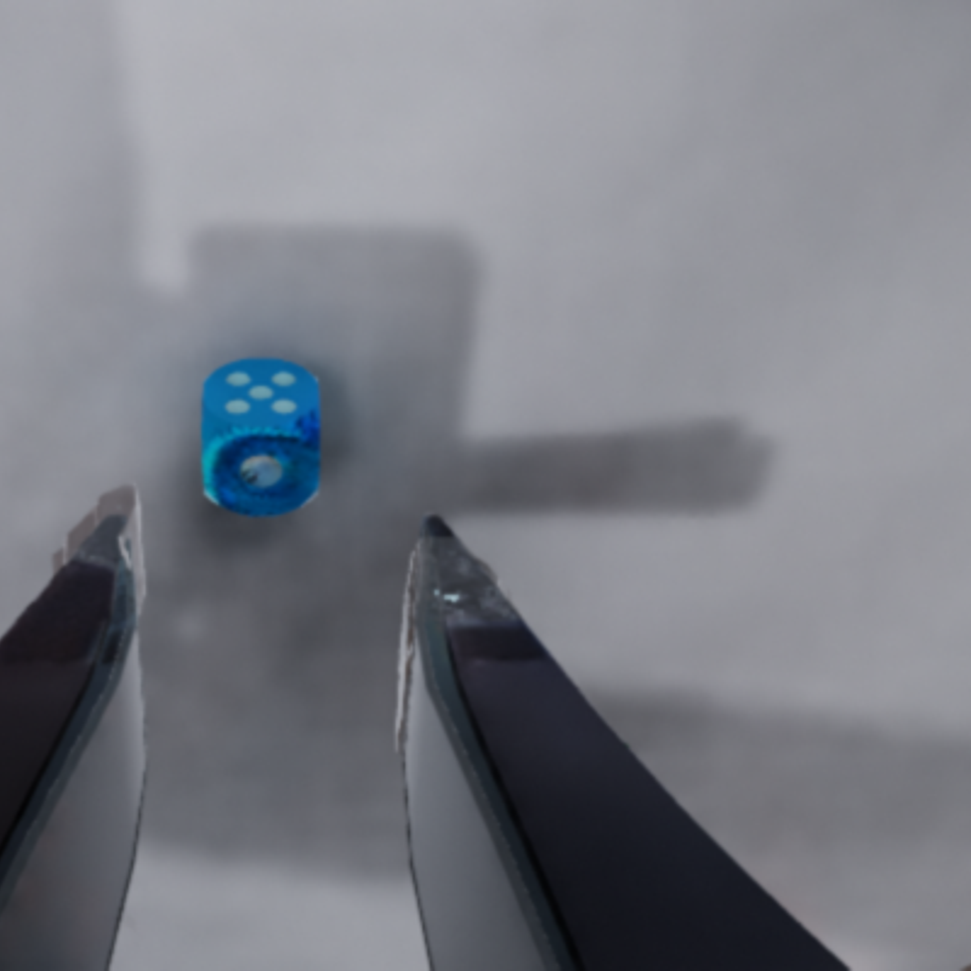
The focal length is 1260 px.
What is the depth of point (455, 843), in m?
0.09
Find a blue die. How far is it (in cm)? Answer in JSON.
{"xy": [260, 435], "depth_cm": 12.6}
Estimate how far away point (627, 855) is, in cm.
7.7
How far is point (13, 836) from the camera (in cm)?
7.9
